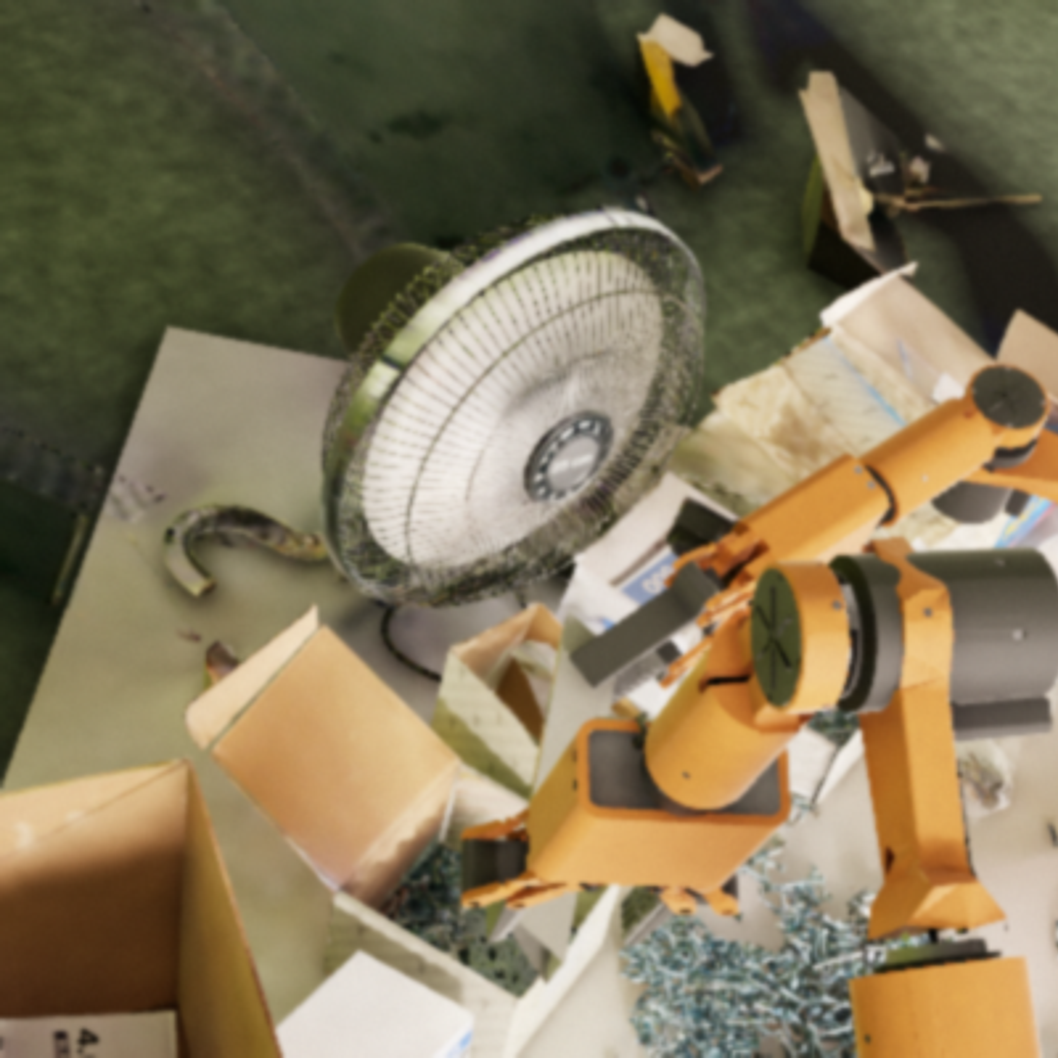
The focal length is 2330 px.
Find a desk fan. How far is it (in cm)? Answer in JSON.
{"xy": [538, 382], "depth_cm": 149.7}
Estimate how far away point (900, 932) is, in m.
0.770
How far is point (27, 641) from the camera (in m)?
1.567
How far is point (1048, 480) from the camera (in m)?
1.392
